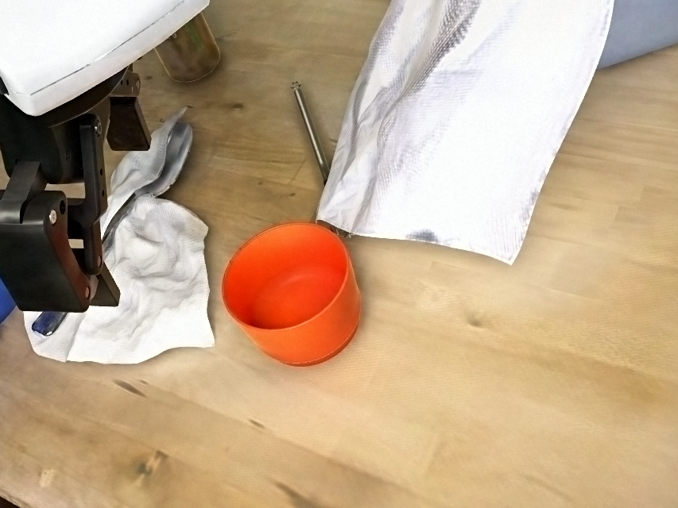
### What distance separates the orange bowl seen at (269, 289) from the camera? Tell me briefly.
Close to 47.7 centimeters.

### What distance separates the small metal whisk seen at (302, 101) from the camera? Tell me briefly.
Close to 58.1 centimeters.

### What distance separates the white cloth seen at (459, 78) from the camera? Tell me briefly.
Close to 40.1 centimeters.

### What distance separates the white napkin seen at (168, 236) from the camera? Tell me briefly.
Close to 52.7 centimeters.

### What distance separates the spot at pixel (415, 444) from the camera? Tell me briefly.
Close to 40.3 centimeters.

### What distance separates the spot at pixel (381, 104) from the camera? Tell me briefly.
Close to 45.7 centimeters.

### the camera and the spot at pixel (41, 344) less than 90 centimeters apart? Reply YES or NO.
YES

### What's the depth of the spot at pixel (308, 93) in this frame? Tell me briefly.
Somewhere near 59.8 centimeters.

